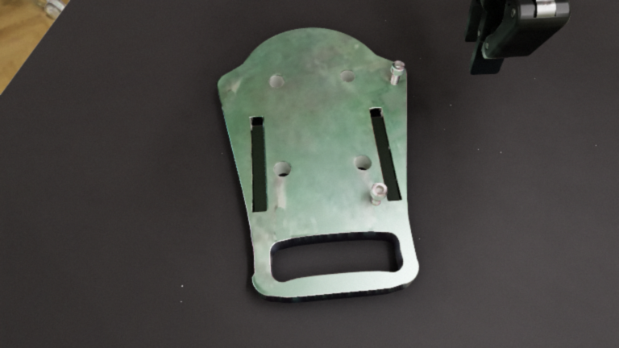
**Let me know the depth of the bolt @ (380, 193). Give it in cm. No need to be exact. Digits only.**
33

**Let me know the depth of the metal mounting plate @ (344, 125). Give it in cm. No need to be exact. Digits only.**
39

**Let me know the depth of the surface at (123, 33). Give it in cm. No need to be exact. Digits only.**
47

**Let me know the depth of the surface at (329, 41). Give it in cm. No need to be exact. Digits only.**
44

